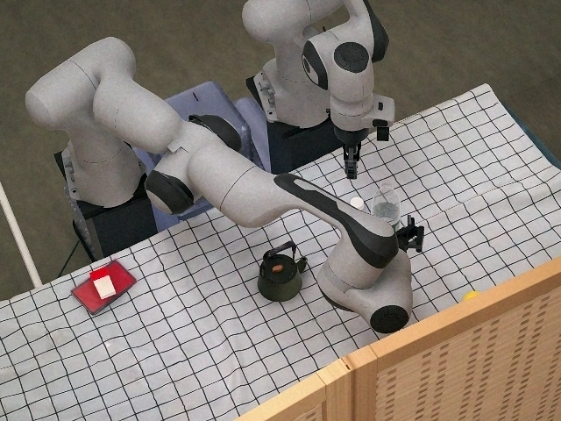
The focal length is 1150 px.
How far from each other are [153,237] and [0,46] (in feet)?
5.756

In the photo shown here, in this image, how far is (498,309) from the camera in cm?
128.9

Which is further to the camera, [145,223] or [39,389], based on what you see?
[145,223]

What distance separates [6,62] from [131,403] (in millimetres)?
2012

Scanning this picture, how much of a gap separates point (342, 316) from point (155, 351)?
1.299 ft

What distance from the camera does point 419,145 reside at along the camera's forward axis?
2.696 meters

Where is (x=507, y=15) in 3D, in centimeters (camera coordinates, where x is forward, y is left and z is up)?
(401.0, -79.2, 67.9)

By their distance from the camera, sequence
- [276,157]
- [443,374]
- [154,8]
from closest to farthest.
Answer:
[443,374] < [276,157] < [154,8]

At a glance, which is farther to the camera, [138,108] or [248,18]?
[248,18]

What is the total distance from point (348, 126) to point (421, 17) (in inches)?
70.71

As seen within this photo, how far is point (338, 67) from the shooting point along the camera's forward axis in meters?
2.230

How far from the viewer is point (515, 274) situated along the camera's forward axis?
246.4 cm

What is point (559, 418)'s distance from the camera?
168.5 centimetres

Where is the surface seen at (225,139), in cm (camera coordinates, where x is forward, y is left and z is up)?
(223.5, 10.6, 13.7)

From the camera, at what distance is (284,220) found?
8.440 ft

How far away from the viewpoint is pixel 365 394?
4.226 feet

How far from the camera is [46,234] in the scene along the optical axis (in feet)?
11.596
